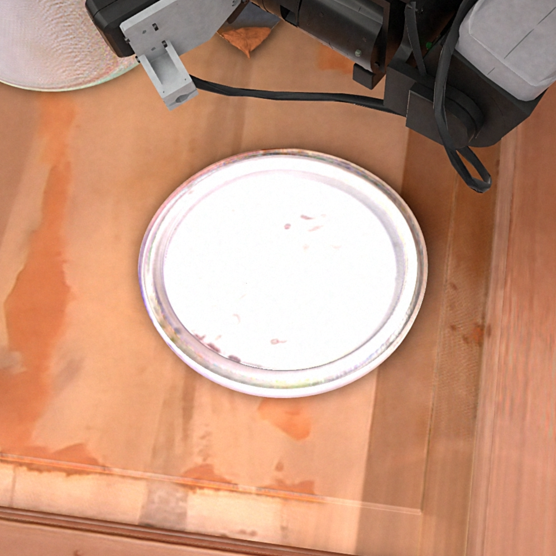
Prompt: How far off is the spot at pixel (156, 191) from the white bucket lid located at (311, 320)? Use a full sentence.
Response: The spot at pixel (156, 191) lies at a distance from the white bucket lid located at (311, 320) of about 14.8 cm.

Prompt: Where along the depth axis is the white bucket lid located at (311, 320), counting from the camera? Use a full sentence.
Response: Seen from the camera, the white bucket lid located at (311, 320) lies at a depth of 79.2 cm.

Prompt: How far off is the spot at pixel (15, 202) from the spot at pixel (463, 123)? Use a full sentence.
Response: distance from the spot at pixel (463, 123) to the spot at pixel (15, 202) is roughly 35.2 cm

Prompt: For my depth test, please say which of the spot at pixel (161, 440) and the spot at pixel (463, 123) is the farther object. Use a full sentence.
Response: Given the spot at pixel (161, 440) and the spot at pixel (463, 123), the farther one from the lens is the spot at pixel (161, 440).

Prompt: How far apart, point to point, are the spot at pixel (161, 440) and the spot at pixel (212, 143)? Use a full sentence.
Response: The spot at pixel (161, 440) and the spot at pixel (212, 143) sit about 22.1 cm from each other.

